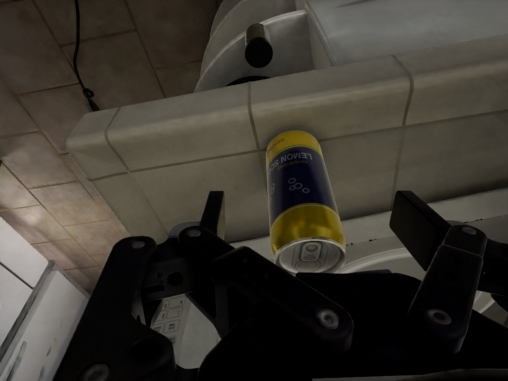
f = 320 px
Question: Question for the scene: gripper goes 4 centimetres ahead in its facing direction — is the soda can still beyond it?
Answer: yes

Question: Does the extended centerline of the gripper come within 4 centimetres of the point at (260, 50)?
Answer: no

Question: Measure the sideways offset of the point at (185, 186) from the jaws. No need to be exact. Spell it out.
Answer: eleven centimetres to the left

